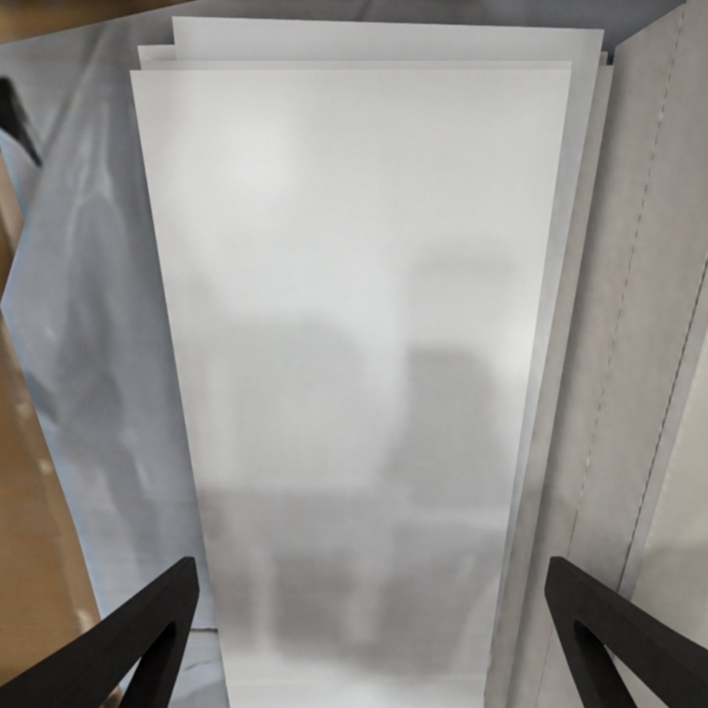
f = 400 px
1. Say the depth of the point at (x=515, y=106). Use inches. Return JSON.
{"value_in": 3.5}
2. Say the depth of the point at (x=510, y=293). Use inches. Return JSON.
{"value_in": 4.1}
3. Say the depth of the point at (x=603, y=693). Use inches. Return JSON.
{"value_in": 3.6}
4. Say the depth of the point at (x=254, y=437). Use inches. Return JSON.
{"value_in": 4.5}
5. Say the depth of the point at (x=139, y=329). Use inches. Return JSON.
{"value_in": 4.8}
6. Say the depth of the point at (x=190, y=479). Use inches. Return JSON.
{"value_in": 5.4}
